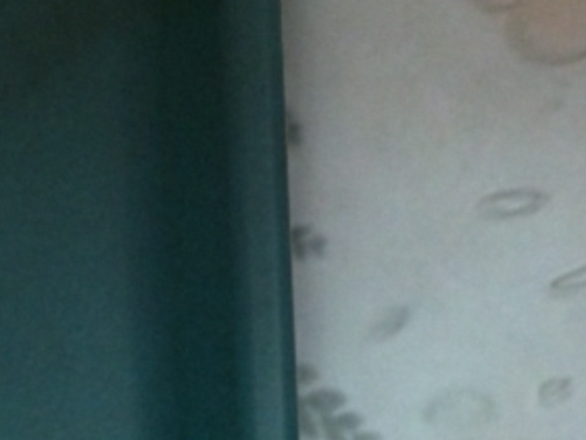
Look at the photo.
Compute the depth of point (x=213, y=126) in camera coordinates.
[A] 147 mm [B] 43 mm [C] 65 mm [D] 98 mm
A
Depth to point (x=232, y=332), please.
[A] 56 mm [B] 91 mm [C] 148 mm
C
Compute the depth of point (x=351, y=292) in camera coordinates.
[A] 164 mm [B] 113 mm
A
What distance is there between point (x=357, y=257) and point (x=351, y=292)?
4 mm.
please estimate depth for point (x=326, y=144)
[A] 81 mm [B] 20 mm [C] 162 mm [D] 40 mm
C
What's the range from the camera to point (x=286, y=424)?
[A] 149 mm [B] 82 mm
A
How far apart, point to point, are point (x=326, y=144) and point (x=232, y=332)?
[A] 14 mm [B] 25 mm [C] 8 mm [D] 44 mm
B
the depth at point (x=107, y=161)?
[A] 468 mm [B] 226 mm [C] 157 mm [D] 325 mm
C
